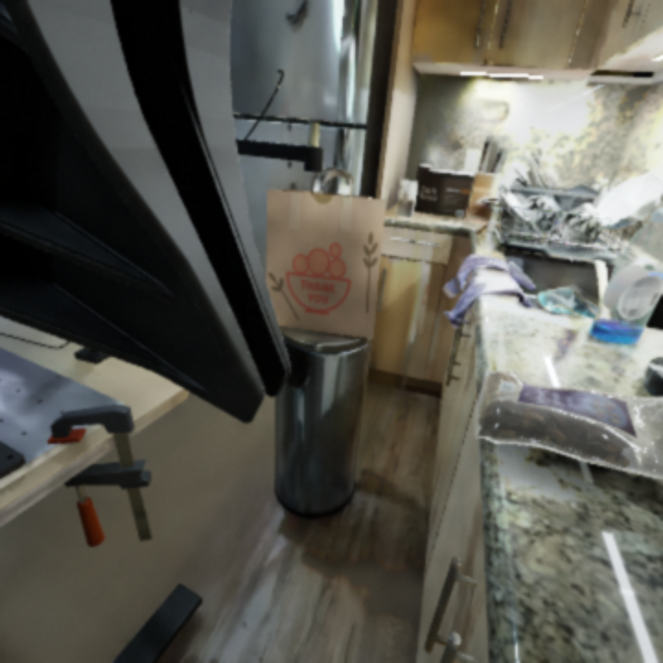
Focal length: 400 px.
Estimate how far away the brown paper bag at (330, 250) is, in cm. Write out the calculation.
Real size ≈ 29.0 cm
Edge pixels: (267, 245), (380, 255)
Size in pixels = √((380 - 267)² + (255 - 245)²) = 113 px
Depth = focal length × real size / size in pixels = 400 × 29.0 / 113 = 102.7 cm
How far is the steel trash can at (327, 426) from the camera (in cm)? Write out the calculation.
Real size ≈ 27.0 cm
Edge pixels: (274, 420), (360, 430)
Size in pixels = √((360 - 274)² + (430 - 420)²) = 87 px
Depth = focal length × real size / size in pixels = 400 × 27.0 / 87 = 124.1 cm
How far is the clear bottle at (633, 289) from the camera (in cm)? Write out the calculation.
Real size ≈ 20.6 cm
Edge pixels: (611, 342), (662, 222)
Size in pixels = √((662 - 611)² + (342 - 222)²) = 130 px
Depth = focal length × real size / size in pixels = 400 × 20.6 / 130 = 63.4 cm
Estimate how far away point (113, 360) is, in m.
0.72
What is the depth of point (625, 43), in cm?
117.1
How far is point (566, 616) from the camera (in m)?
0.28
